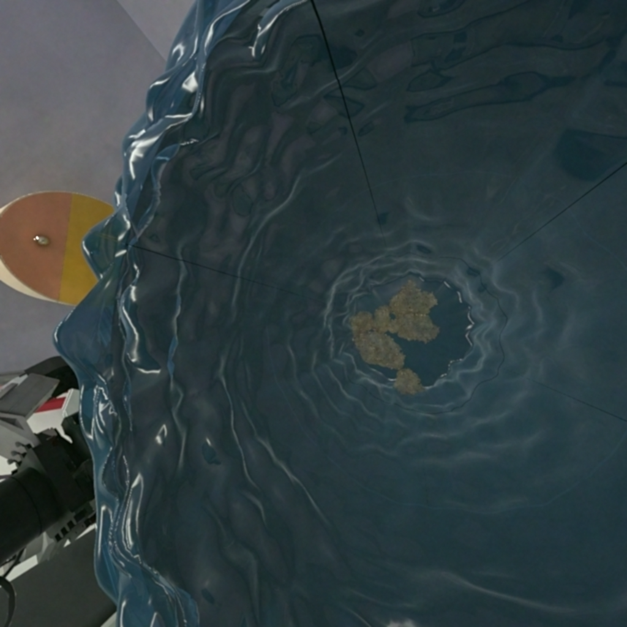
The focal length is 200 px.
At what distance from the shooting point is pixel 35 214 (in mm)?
385

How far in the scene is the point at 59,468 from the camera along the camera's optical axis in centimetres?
18.0

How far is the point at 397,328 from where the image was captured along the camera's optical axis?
0.847 ft

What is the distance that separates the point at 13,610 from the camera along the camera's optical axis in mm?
152

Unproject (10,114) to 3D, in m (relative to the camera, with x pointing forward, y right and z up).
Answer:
(0.404, -0.605, 0.396)

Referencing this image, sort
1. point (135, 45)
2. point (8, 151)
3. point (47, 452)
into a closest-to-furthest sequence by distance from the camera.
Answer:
point (47, 452) → point (8, 151) → point (135, 45)

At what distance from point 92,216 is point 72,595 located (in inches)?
63.13

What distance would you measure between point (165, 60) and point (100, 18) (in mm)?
112

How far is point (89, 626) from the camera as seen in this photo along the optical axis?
2.740ft

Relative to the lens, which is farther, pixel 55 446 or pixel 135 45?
pixel 135 45

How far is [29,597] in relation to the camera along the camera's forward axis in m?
0.839

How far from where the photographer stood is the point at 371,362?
0.858 ft

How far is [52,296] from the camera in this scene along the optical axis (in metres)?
0.412

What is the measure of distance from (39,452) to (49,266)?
1.394ft

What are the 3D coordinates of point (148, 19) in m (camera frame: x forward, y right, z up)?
(0.403, -0.329, 0.585)

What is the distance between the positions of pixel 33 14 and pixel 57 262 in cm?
44.3

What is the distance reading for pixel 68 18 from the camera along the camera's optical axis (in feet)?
1.283

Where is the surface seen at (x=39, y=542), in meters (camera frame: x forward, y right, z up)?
(0.688, -0.931, -0.779)

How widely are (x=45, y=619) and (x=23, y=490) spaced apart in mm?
1508

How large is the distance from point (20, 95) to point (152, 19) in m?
0.300

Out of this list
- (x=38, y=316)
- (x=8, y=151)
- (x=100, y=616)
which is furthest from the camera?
(x=100, y=616)

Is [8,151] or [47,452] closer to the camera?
[47,452]

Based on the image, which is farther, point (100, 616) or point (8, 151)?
point (100, 616)
